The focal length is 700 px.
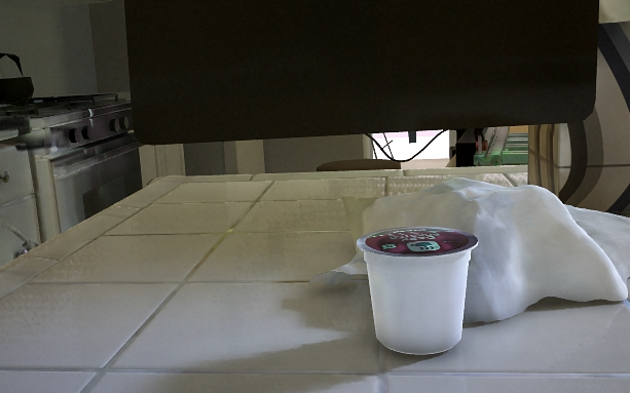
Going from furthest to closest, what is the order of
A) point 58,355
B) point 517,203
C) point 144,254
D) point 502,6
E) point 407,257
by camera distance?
point 144,254 → point 517,203 → point 58,355 → point 407,257 → point 502,6

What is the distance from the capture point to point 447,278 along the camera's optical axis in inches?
10.79

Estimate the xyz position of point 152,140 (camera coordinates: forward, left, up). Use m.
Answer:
(0.108, 0.025, 0.009)

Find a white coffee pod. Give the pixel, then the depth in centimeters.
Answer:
(407, 319), 27.8 centimeters

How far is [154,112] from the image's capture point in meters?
0.107

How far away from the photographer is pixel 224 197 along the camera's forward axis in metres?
0.634

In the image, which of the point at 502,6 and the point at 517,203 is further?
the point at 517,203

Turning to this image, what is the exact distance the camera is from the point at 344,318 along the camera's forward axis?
0.327 meters

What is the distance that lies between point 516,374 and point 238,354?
4.32 inches

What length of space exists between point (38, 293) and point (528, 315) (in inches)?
10.12

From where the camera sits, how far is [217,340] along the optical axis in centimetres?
30.7

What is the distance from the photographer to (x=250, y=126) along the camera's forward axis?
0.106 metres

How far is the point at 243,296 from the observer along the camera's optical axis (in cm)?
36.5

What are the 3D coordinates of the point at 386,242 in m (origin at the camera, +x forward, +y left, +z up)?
(0.286, -0.029, -0.019)

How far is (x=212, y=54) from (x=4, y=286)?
0.342 m

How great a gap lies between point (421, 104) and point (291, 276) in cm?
29.7

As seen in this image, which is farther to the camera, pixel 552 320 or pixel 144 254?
pixel 144 254

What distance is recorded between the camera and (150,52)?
10.6cm
